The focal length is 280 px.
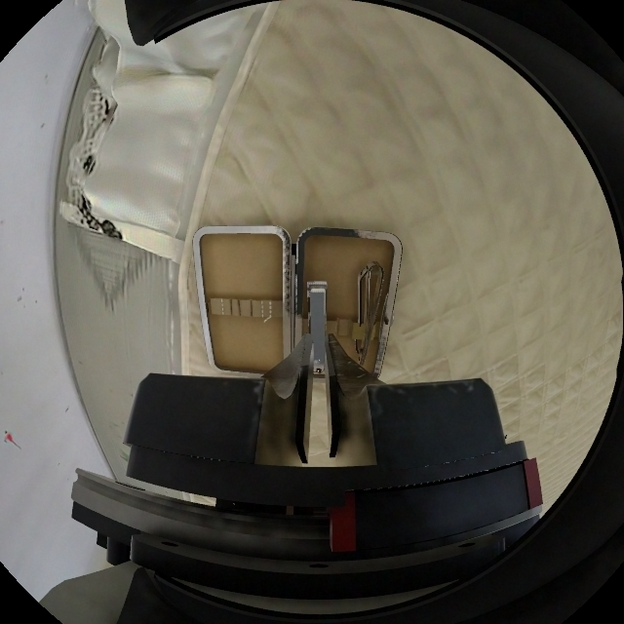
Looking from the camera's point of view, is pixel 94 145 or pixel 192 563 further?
pixel 94 145

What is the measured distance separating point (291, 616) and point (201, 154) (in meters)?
0.194

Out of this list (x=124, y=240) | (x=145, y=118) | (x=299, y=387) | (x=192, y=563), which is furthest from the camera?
(x=124, y=240)

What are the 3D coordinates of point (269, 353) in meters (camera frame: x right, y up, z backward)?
(-0.030, -0.029, -0.189)

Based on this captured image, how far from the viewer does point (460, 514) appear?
0.081 ft

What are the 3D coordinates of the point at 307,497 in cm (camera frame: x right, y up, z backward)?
(-0.1, -2.1, -2.7)

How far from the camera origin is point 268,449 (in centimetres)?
3.8

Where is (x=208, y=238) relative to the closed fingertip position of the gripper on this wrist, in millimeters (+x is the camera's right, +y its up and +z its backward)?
(-66, 55, -10)

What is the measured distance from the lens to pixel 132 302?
19.5cm

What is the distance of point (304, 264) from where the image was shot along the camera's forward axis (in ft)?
0.521

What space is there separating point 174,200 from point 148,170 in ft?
0.100

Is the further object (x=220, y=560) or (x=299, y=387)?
(x=299, y=387)

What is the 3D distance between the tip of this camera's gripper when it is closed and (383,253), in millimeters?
60

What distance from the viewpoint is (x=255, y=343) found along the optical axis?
18.6 centimetres

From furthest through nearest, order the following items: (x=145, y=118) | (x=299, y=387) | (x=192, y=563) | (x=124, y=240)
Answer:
(x=124, y=240), (x=145, y=118), (x=299, y=387), (x=192, y=563)

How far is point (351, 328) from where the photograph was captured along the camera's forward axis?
0.172 metres

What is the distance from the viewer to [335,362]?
10.1 centimetres

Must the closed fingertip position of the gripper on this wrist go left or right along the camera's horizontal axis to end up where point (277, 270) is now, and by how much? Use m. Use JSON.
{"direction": "left", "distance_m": 0.024}

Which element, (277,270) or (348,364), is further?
(277,270)

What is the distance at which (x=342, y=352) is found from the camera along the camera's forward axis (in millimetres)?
113

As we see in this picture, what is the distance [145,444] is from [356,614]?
0.107 feet

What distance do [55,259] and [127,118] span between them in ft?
0.508

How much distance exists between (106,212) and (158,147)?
63 millimetres

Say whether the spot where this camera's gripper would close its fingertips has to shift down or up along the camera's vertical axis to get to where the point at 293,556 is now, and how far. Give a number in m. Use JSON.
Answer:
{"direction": "down", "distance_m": 0.022}

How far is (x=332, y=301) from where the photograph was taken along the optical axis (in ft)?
0.557

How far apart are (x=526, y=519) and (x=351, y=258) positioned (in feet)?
0.483

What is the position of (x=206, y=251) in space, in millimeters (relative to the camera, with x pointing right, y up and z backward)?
(-65, 38, -158)
